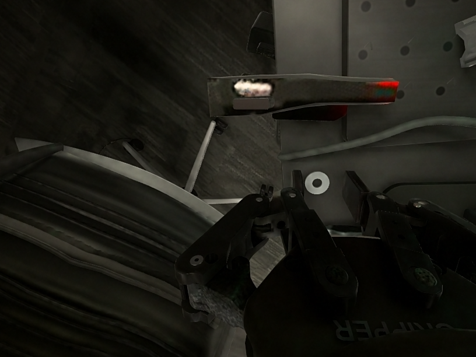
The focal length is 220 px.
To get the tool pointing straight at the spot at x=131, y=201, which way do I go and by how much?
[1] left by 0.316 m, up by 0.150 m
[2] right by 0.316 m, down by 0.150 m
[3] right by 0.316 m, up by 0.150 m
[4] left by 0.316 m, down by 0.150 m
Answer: 4
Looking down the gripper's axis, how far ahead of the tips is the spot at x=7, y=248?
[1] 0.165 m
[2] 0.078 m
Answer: 2
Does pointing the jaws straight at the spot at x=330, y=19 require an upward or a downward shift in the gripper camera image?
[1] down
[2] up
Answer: 2
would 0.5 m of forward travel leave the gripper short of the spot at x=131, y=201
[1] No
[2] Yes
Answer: 1
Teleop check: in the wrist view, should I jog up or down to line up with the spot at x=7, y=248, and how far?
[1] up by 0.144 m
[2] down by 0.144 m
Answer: 2
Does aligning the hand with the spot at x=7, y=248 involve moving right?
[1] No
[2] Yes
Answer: 1
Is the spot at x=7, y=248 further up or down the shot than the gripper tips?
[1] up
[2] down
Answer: 2
